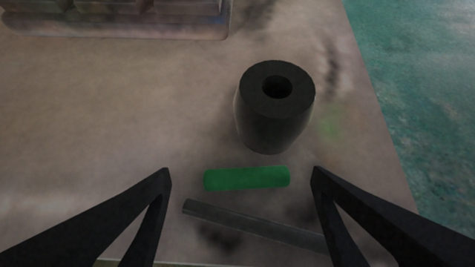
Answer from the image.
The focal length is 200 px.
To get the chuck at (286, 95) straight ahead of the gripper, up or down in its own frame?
It's up.

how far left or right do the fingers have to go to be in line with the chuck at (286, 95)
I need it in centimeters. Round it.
Roughly 3 cm right.

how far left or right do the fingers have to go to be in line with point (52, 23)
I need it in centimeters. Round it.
Roughly 19 cm left.

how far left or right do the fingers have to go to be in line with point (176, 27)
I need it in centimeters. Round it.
Roughly 6 cm left.

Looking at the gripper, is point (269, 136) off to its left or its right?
I'd say right.

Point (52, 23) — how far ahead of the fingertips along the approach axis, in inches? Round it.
5 in ahead.

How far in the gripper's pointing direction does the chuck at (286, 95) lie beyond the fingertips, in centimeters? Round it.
Roughly 3 cm.

